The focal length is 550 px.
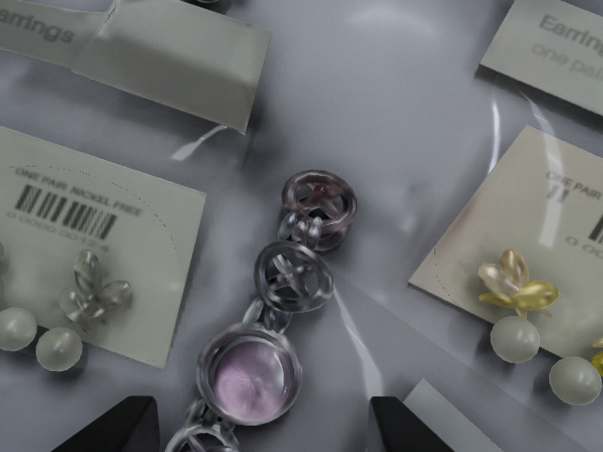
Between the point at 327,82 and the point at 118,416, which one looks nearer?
the point at 118,416

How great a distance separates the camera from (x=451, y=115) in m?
0.110

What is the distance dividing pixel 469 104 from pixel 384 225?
3.0cm

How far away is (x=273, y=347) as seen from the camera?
100 millimetres

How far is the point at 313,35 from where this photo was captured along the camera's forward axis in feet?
0.375

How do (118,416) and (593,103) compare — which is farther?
(593,103)

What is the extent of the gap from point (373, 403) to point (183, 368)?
4.3cm

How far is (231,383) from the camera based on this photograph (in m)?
0.098

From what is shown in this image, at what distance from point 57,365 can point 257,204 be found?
4.8cm

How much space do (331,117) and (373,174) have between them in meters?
0.015

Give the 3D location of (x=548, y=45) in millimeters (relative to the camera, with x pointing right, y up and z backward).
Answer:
(47, 34, -105)

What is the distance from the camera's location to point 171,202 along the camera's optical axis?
0.100m

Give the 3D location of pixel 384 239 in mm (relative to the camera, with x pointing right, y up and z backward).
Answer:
(16, -3, -108)

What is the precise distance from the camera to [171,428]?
0.107m

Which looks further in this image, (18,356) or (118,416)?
(18,356)

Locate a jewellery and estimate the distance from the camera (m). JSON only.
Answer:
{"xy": [234, 379], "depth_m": 0.099}

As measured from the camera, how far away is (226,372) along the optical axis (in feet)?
0.325

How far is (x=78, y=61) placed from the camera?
10.1cm
